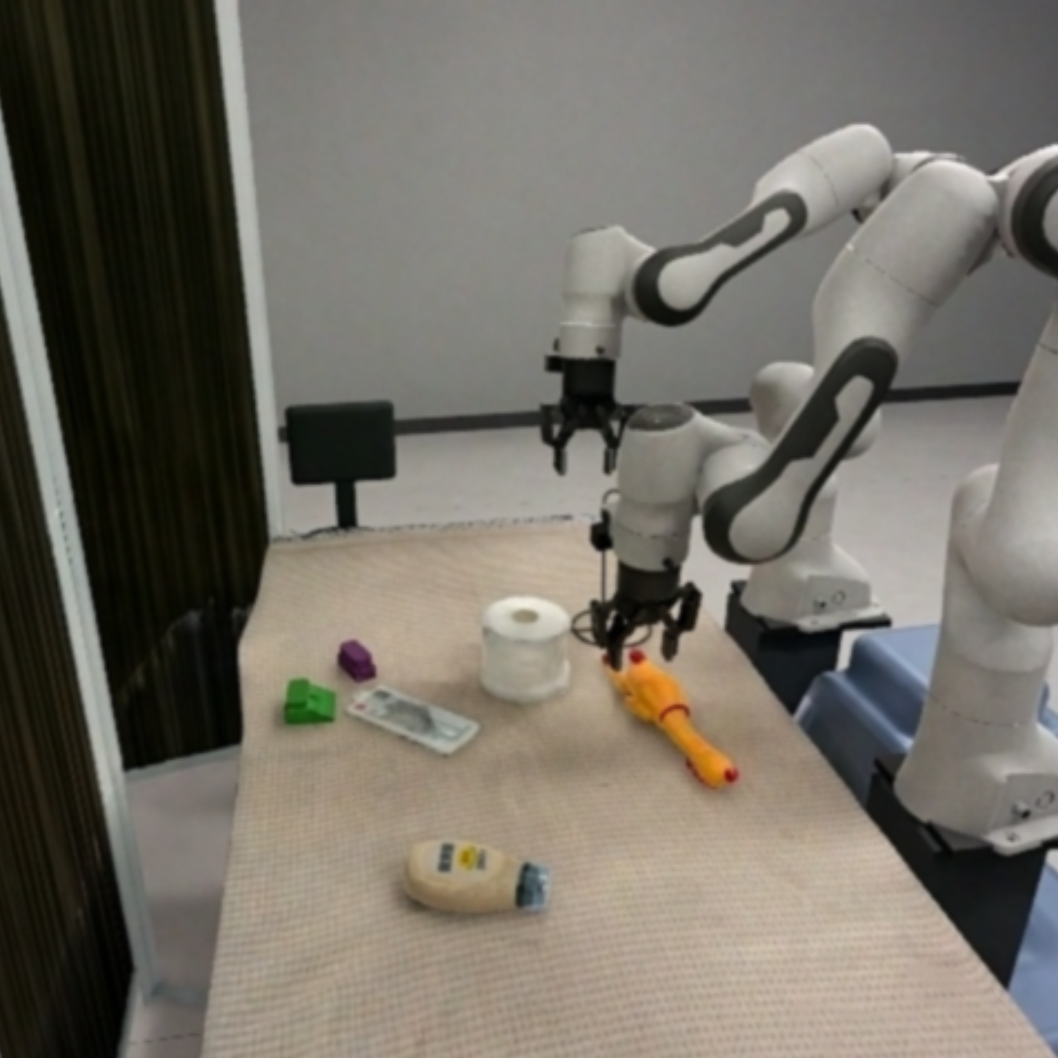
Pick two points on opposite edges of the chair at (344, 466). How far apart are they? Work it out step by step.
Physical size ≈ 25.8 cm
Edges: (289, 470), (395, 464)
Apparent size = √((395 - 289)² + (470 - 464)²) = 106 px
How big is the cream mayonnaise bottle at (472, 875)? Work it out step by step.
Physical size ≈ 14.8 cm
Edges: (405, 875), (551, 875)
Apparent size = 551 - 405 = 146 px
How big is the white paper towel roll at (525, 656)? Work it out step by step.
Physical size ≈ 15.8 cm
Edges: (525, 595), (525, 701)
Apparent size = 701 - 595 = 106 px
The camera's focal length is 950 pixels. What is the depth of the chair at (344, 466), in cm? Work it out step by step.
Depth = focal length · physical size / apparent size = 950 · 25.8 / 106 = 231.2 cm
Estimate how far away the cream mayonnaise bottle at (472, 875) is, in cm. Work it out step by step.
Depth = focal length · physical size / apparent size = 950 · 14.8 / 146 = 96.3 cm
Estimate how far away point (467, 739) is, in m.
1.232
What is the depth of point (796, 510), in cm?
94.6
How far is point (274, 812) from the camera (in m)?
1.110
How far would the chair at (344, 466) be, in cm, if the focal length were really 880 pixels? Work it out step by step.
Depth = focal length · physical size / apparent size = 880 · 25.8 / 106 = 214.2 cm
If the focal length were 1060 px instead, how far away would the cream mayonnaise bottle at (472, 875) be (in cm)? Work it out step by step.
Depth = focal length · physical size / apparent size = 1060 · 14.8 / 146 = 107.5 cm
